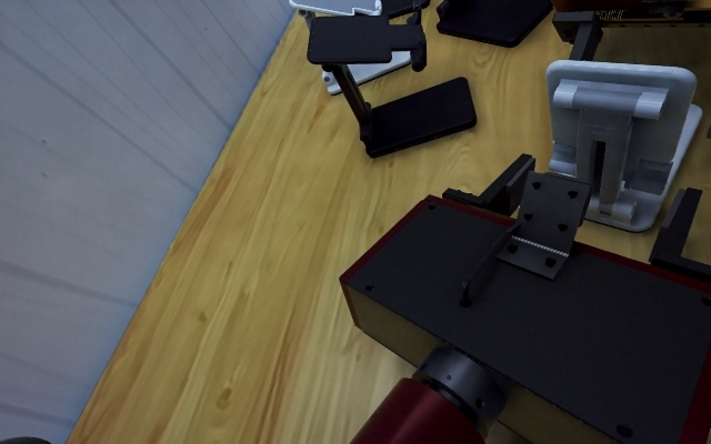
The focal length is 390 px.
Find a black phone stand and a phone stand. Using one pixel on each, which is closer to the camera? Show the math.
Black phone stand: at (439, 104), depth ≈ 38.5 cm
Phone stand: at (632, 118), depth ≈ 20.3 cm
Comparison: 20.3 < 38.5
Closer: phone stand
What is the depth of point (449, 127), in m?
0.36
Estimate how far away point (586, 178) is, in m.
0.24
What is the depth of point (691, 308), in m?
0.15
